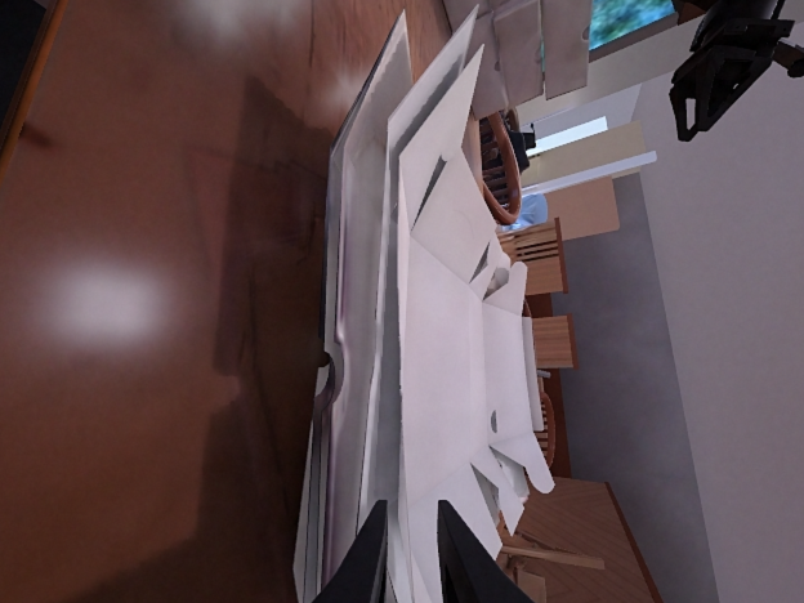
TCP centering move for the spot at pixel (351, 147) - 2.2 centimeters to the left / 11.9 centimeters up
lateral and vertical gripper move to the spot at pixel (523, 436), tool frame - 15.3 centimeters to the right / 13.6 centimeters down
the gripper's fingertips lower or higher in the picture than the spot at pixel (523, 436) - lower
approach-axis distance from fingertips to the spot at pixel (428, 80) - 4.9 centimeters
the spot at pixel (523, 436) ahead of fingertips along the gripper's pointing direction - 25.5 centimeters
